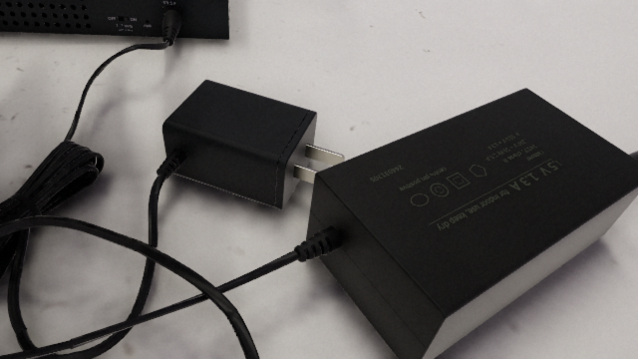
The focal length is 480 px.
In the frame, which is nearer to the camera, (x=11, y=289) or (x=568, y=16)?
(x=11, y=289)

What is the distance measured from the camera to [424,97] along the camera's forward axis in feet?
0.814

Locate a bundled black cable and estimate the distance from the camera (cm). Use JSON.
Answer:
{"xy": [49, 182], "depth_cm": 16.6}

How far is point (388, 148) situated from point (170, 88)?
0.404 ft

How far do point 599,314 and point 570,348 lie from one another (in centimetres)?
2.0

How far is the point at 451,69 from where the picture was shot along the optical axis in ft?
0.889

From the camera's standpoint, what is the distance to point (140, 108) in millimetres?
218

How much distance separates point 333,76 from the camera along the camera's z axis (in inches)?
9.96

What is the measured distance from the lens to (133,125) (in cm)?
20.9

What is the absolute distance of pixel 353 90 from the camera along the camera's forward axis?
24.6 centimetres

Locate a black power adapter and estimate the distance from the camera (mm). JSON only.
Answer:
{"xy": [465, 227], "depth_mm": 138}

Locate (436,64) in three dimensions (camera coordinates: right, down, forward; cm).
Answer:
(6.7, -6.6, 27.3)

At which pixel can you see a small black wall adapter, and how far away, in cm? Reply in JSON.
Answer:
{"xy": [277, 140], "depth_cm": 17.2}

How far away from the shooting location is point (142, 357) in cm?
13.8

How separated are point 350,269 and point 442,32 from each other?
20.5 centimetres

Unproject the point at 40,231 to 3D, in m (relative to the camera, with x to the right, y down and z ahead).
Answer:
(-0.096, 0.018, 0.165)

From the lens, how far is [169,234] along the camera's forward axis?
17.0 centimetres

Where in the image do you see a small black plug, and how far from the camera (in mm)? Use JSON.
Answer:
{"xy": [170, 31], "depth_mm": 236}

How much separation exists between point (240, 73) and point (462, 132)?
0.125 meters

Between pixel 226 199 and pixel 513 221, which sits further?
pixel 226 199
